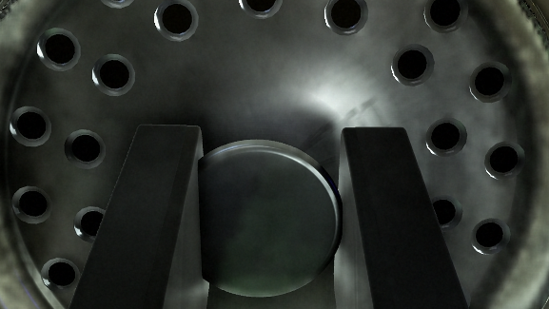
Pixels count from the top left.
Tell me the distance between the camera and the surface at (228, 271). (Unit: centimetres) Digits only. 7.8
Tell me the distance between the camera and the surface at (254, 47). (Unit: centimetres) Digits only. 8.5
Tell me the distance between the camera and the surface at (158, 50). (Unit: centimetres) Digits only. 8.5
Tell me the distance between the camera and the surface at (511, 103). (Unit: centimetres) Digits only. 8.6
